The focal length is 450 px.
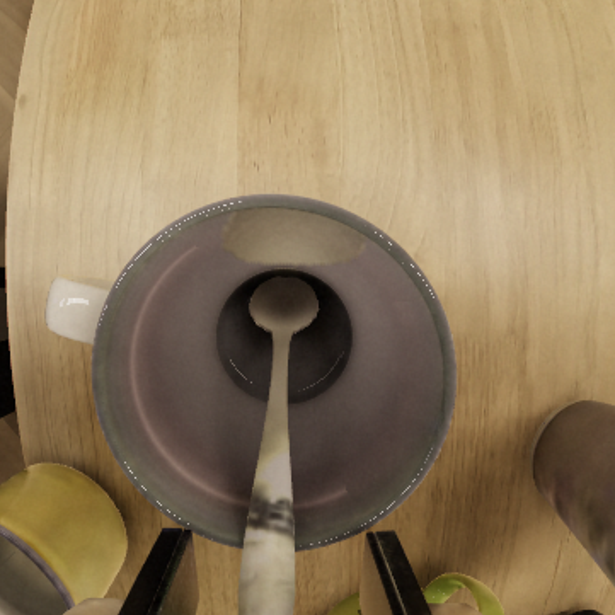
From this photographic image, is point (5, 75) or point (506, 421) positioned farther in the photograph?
point (5, 75)

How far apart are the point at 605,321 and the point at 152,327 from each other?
0.24m

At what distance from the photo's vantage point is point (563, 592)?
9.21 inches

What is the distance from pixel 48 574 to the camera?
13.8cm

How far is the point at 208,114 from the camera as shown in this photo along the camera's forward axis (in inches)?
8.63

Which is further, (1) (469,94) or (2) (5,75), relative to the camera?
(2) (5,75)

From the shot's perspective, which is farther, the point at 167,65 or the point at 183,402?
the point at 167,65

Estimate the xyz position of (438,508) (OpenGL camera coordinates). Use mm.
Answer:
(75, -111, -229)

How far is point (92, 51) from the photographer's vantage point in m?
0.22

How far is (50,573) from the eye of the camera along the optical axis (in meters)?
0.14

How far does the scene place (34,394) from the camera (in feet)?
0.73

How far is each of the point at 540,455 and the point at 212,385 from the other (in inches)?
6.86

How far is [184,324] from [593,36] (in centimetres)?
30.6

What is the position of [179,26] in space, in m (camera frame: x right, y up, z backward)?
(-0.070, 0.161, -0.217)

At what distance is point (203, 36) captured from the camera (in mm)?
217

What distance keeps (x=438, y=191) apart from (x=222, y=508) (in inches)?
7.25

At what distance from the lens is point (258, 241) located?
0.13m

